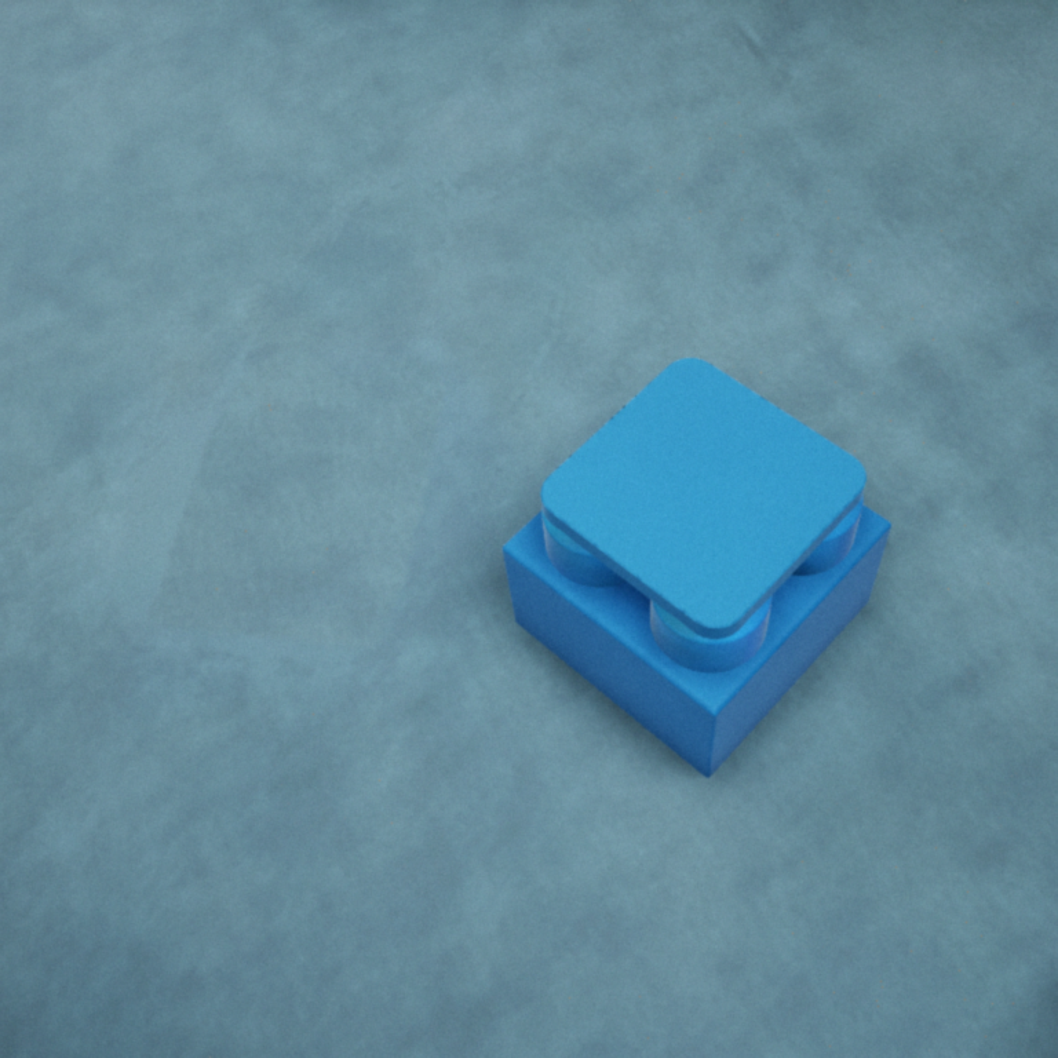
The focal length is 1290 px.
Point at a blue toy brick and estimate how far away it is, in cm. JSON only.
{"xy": [714, 528], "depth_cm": 27.2}
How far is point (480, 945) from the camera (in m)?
0.288
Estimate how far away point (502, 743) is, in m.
0.313
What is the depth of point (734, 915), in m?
0.287
